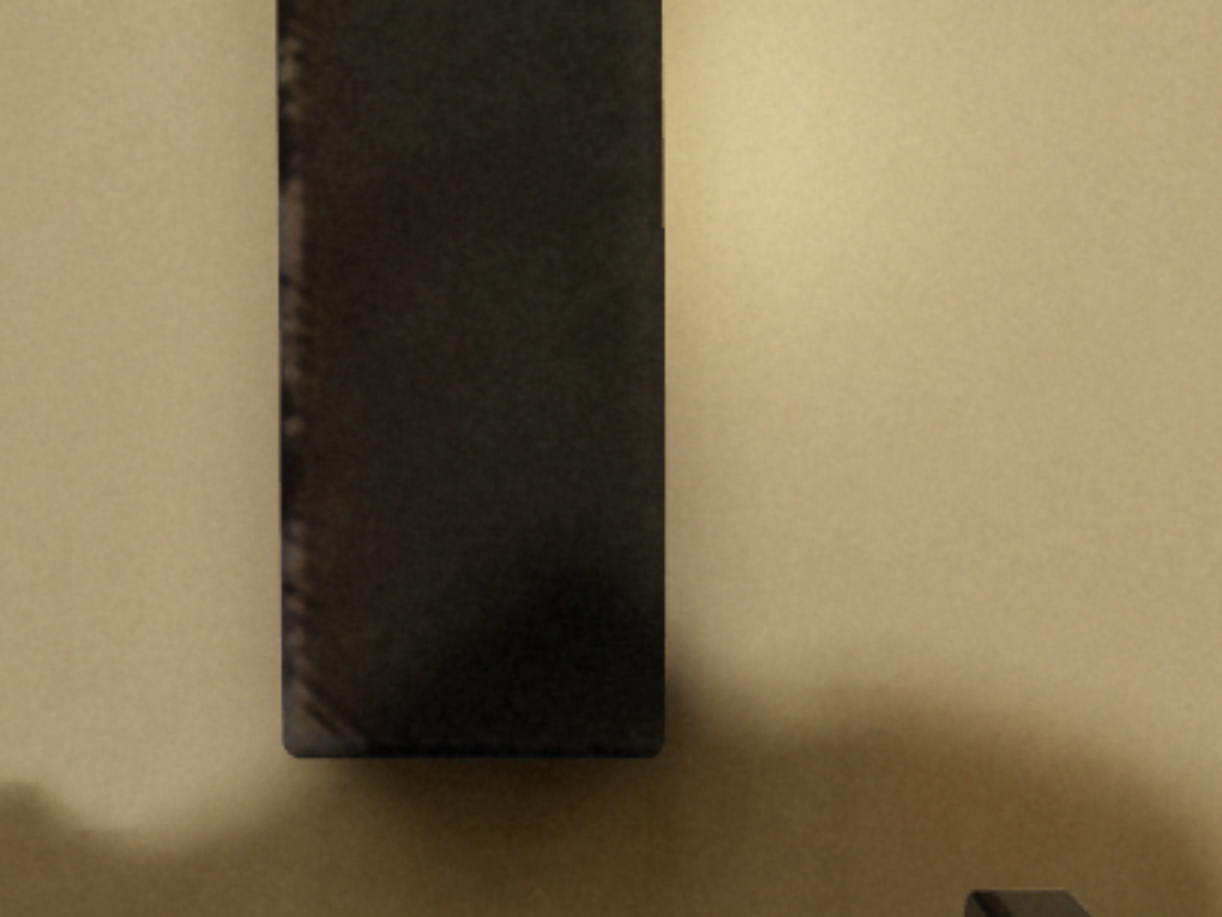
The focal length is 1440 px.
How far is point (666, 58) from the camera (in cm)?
21.0
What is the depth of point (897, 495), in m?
0.208
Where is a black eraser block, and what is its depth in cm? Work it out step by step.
Pixel: (528, 64)
Edge pixels: (278, 271), (664, 271)
Span in pixels = 664 - 278 = 386 px
Physical span ≈ 4.9 cm
Distance from the camera = focal length × physical span / span in pixels = 1440 × 4.9 / 386 = 18.3 cm
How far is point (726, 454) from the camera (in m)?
0.209
